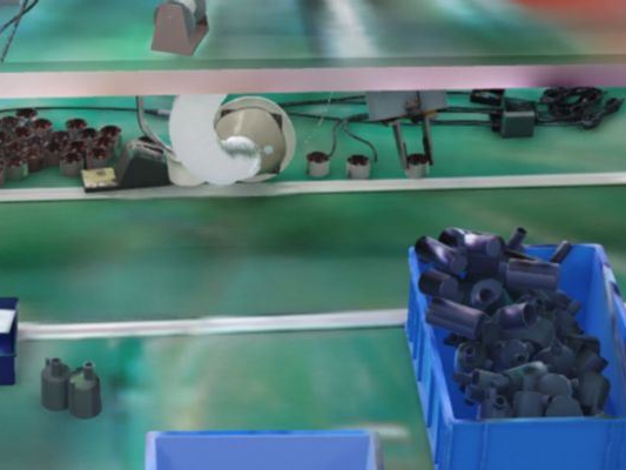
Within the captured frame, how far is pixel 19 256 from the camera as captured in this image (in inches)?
134.60

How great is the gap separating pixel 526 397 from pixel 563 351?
6.71 inches

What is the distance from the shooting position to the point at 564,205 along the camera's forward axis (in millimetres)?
3639

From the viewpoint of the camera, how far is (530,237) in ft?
11.606

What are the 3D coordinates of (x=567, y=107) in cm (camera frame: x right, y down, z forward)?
(53.7, -26.9, 394.0)

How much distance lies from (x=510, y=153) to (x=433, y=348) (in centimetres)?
93.1

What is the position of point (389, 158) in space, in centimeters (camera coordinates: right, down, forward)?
(15.4, -15.5, 376.0)

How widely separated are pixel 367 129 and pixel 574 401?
1133mm

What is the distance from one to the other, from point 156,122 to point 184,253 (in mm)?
480

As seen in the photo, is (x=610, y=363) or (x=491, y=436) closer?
(x=491, y=436)

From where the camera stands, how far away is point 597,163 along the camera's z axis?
3.773 m

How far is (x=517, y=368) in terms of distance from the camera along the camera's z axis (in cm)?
293.3

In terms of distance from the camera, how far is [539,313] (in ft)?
10.206

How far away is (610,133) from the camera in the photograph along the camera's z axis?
3.877 meters

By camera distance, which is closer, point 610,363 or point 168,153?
point 610,363

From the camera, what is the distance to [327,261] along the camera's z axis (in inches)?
135.64

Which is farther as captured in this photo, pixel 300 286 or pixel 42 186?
pixel 42 186
